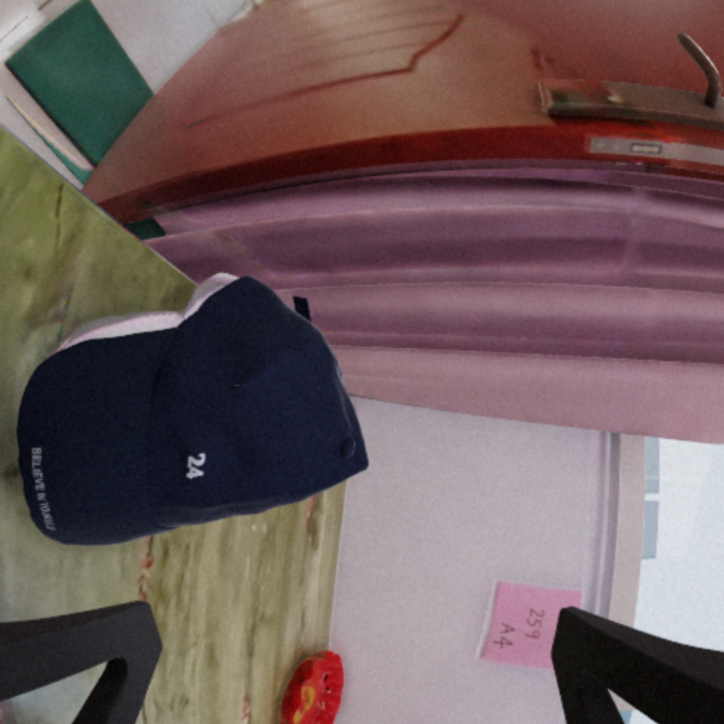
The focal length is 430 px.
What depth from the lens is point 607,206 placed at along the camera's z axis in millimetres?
510

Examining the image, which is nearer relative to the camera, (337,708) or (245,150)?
(245,150)

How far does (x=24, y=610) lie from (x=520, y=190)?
2.300 feet

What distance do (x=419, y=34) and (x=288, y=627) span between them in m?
0.93

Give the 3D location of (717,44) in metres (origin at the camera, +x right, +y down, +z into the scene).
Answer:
(0.551, -0.520, 0.379)

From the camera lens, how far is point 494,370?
1.665ft

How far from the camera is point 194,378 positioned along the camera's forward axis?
0.24 m

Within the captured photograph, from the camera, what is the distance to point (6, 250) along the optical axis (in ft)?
0.66

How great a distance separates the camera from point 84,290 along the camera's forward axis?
0.27m

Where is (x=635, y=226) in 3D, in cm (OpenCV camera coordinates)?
(38.9, -19.8, 51.0)

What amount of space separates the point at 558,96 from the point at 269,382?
417 millimetres

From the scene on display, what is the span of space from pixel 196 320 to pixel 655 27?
0.80m

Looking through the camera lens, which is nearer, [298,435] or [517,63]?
[298,435]

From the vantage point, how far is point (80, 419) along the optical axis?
20.5 centimetres

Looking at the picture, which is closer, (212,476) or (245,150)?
(212,476)

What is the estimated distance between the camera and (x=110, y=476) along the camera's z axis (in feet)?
0.72

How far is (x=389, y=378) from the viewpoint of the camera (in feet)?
1.89

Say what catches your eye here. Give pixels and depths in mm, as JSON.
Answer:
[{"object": "white cap", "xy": [198, 294], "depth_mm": 303}, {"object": "brown door", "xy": [401, 77], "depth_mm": 489}, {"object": "red fluted dish", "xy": [313, 711], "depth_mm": 571}, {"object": "green slab", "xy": [63, 77], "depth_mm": 569}, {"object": "navy blue cap", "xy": [260, 382], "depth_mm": 261}]
